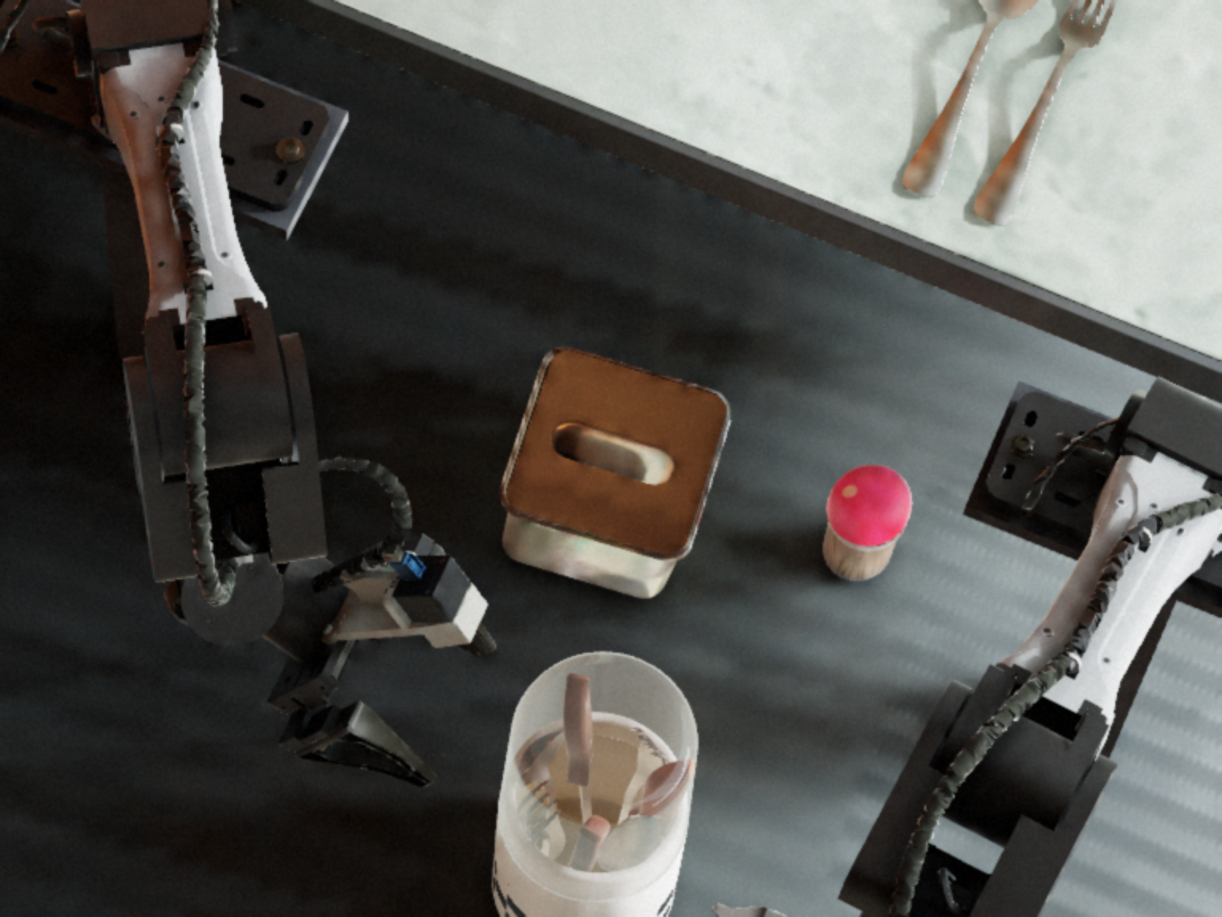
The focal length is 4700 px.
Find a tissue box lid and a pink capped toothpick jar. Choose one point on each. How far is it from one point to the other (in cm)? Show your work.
Tissue box lid: pixel (672, 422), depth ~ 286.7 cm
Pink capped toothpick jar: pixel (834, 548), depth ~ 289.1 cm
Offset across the image ~ 12.6 cm
Depth offset = 289.1 - 286.7 = 2.4 cm
Straight-line distance = sqrt(offset across the image**2 + depth offset**2) = sqrt(12.6**2 + 2.4**2) = 12.8 cm
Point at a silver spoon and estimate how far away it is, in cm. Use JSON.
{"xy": [920, 167], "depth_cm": 268.5}
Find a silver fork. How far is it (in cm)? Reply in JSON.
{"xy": [998, 204], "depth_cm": 267.7}
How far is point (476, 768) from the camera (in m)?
2.858
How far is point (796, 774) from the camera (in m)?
2.866
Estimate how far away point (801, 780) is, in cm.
286.5
